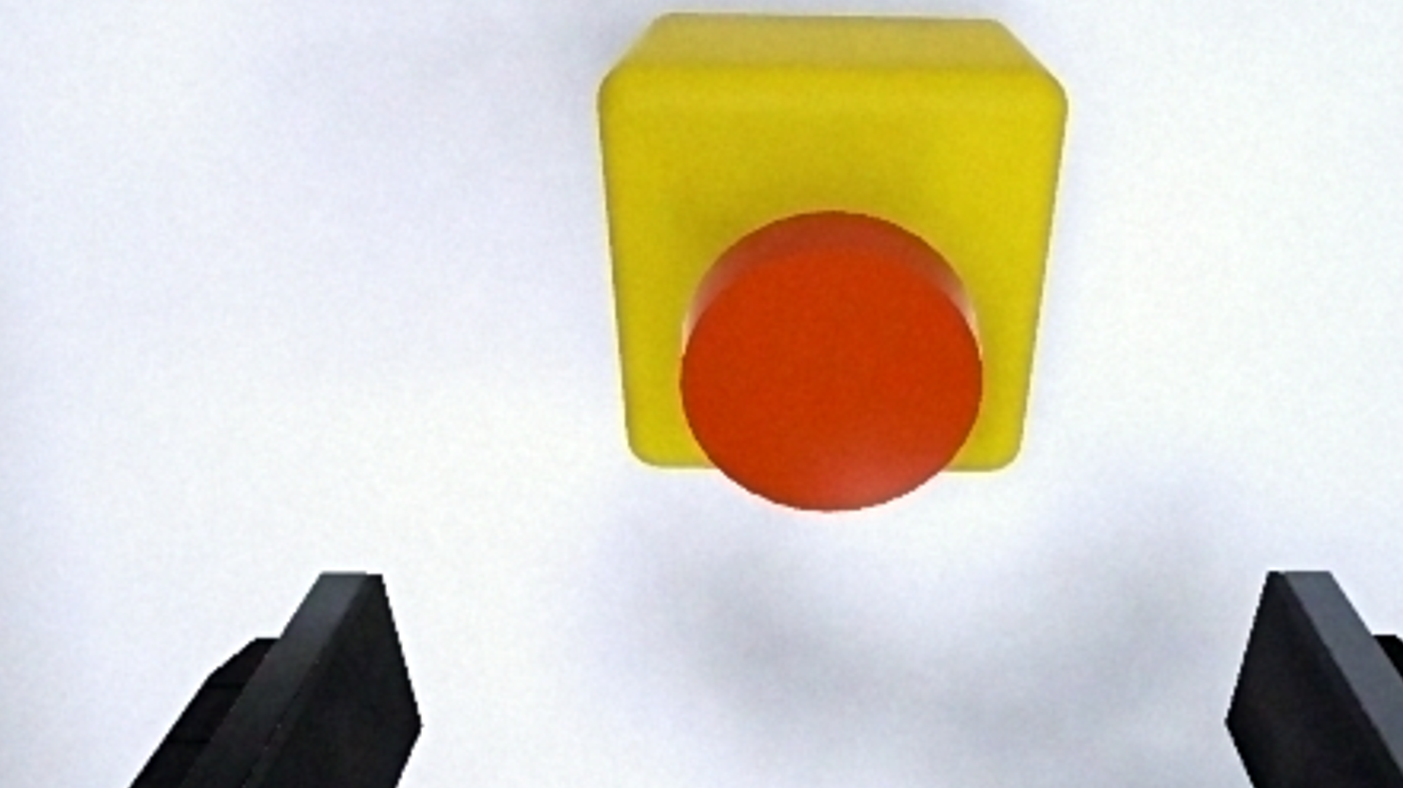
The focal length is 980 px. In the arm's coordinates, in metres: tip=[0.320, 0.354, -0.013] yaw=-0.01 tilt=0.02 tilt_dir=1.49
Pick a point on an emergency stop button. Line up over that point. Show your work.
Emergency stop button: pixel (894, 177)
Where the gripper would land: (819, 453)
Gap right in the picture ≈ 0.011 m
Gap up in the picture ≈ 0.029 m
Picture right, in the arm's axes = (cos(yaw), sin(yaw)) = (cos(-0.01), sin(-0.01)) = (1.000, -0.010)
Picture up, in the arm's axes = (-sin(yaw), cos(yaw)) = (0.010, 1.000)
Move = gap right × picture right + gap up × picture up = 0.011 × (1.000, -0.010) + 0.029 × (0.010, 1.000) = (0.011, 0.029) m
New position = tip + move = (0.320, 0.354) + (0.011, 0.029) = (0.331, 0.383) m
Distance to move = √(0.011² + 0.029²) = 0.031 m
Lined up before the move (within 0.02 m)? 0.031 ≥ 0.02, so no
